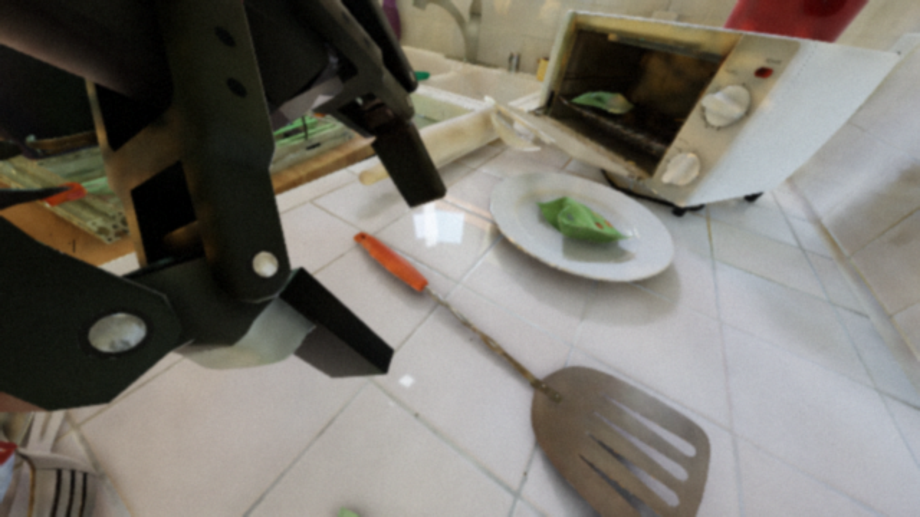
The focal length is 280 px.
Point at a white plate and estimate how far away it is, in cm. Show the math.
Location: (650, 260)
Opposite edges: (490, 196), (672, 257)
Size in the image = sqrt((672 - 490)^2 + (257 - 196)^2) = 192 px
True size: about 20.4 cm
Depth = focal length * true size / size in the image = 280 * 20.4 / 192 = 29.8 cm
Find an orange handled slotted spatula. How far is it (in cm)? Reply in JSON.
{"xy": [552, 414], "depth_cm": 17.9}
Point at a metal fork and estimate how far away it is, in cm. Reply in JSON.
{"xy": [42, 467], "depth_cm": 12.1}
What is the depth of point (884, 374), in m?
0.237
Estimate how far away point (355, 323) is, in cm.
7.0
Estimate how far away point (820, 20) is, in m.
0.306
